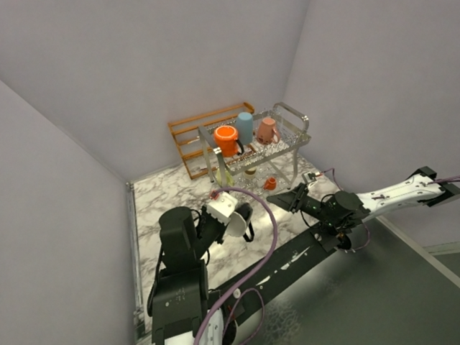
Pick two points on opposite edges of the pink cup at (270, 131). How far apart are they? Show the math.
True size ≈ 7.0 cm
Opposite edges: (258, 131), (277, 131)
Size in pixels = 277 - 258 = 19 px
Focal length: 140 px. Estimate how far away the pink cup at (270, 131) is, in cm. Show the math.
Distance from the camera = focal length * true size / size in pixels = 140 * 7.0 / 19 = 51.6 cm
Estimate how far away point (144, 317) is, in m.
0.493
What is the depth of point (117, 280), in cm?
51.5
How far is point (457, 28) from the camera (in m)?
0.380
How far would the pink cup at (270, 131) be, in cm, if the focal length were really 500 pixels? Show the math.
Distance from the camera = focal length * true size / size in pixels = 500 * 7.0 / 19 = 184.2 cm
